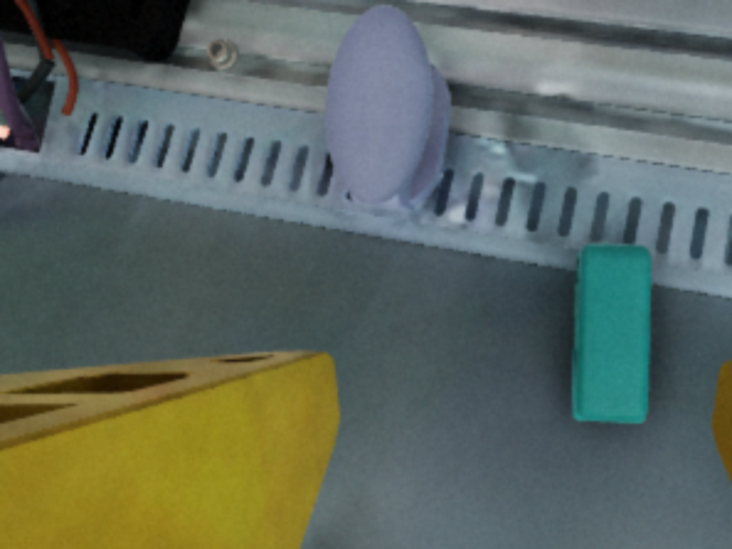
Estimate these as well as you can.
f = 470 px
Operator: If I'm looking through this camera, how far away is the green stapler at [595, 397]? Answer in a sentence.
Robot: The depth is 4.7 inches.
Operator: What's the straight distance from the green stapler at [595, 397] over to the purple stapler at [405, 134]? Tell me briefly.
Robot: Looks like 3.7 inches.
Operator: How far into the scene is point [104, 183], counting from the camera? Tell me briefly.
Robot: Roughly 8.4 inches from the viewpoint.
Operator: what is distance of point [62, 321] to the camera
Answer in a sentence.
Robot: Point [62, 321] sits about 8.4 inches away.
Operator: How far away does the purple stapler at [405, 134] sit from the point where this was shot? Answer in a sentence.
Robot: It's 5.4 inches away.
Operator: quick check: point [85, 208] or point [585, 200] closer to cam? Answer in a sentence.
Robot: It looks like point [585, 200] is nearer.
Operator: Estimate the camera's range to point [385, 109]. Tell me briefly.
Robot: Approximately 5.4 inches.
